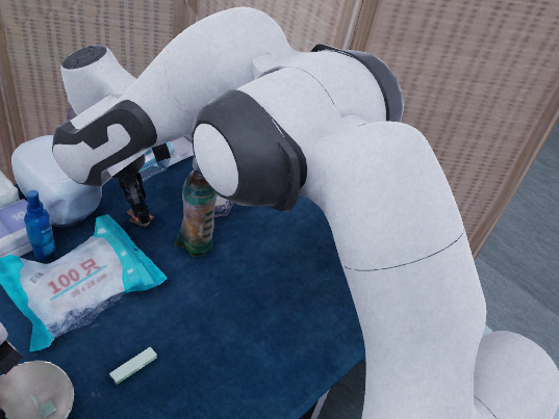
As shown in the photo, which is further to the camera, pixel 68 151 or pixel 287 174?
pixel 68 151

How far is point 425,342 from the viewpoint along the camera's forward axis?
48.1cm

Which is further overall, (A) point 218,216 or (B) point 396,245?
(A) point 218,216

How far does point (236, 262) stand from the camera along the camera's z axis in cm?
111.3

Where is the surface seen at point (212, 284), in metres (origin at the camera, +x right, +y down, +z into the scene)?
(-0.121, 0.136, 1.068)

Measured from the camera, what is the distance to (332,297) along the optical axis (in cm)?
108.9

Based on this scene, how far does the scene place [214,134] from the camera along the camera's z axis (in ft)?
1.610

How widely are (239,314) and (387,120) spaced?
56.5 cm

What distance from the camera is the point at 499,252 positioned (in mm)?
2349

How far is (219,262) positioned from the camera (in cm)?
110.7

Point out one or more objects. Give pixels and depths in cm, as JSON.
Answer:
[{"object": "blue spray bottle", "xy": [44, 234], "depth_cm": 99.6}, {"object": "plastic drink bottle", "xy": [196, 212], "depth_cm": 100.4}, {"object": "white plastic package", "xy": [71, 277], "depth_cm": 96.7}]

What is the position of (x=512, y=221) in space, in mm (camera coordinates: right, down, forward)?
(981, 53, 2492)

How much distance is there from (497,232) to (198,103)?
2.076m

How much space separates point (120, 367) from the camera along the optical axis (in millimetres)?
915

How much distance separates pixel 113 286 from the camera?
991 mm

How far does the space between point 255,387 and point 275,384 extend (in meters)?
0.033

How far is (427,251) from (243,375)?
1.849 feet

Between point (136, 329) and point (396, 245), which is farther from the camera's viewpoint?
point (136, 329)
